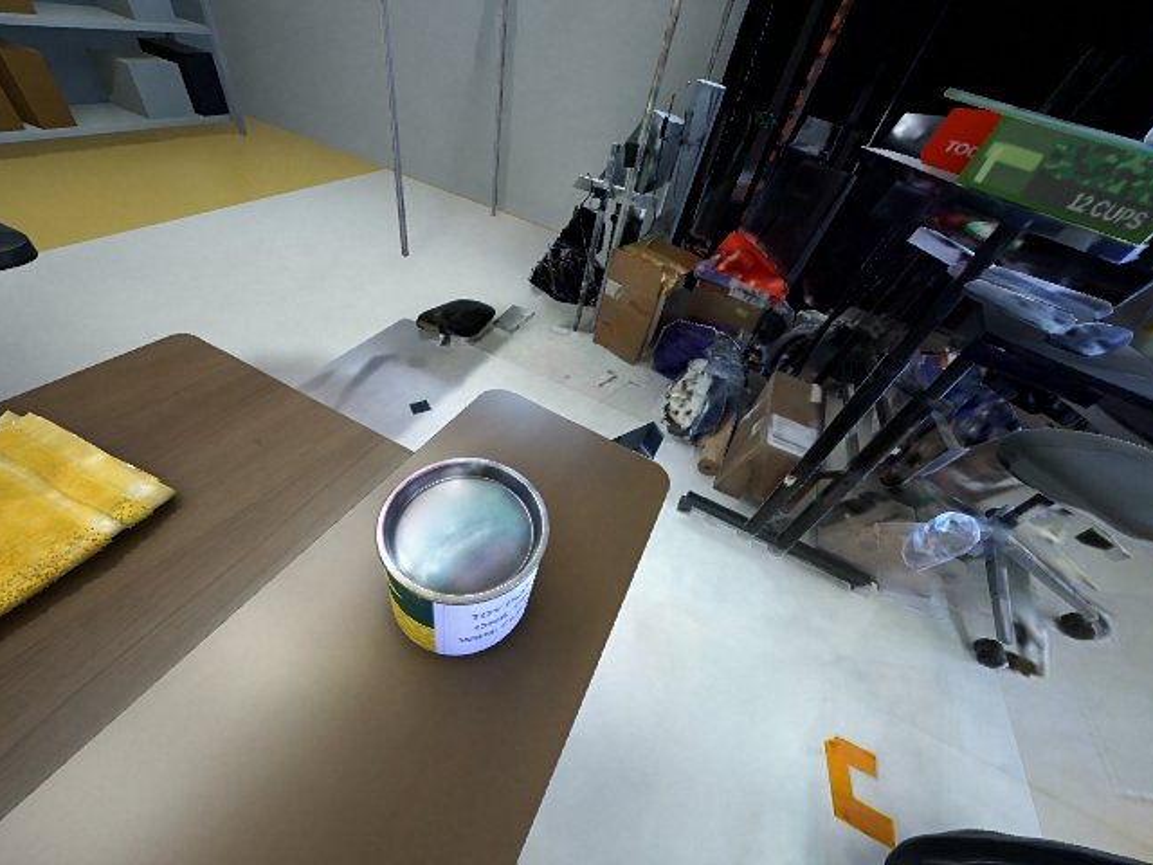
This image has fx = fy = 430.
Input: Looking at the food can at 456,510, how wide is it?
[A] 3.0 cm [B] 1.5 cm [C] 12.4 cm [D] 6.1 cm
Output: [D] 6.1 cm
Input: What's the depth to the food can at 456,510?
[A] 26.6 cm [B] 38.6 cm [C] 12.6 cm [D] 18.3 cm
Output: [D] 18.3 cm
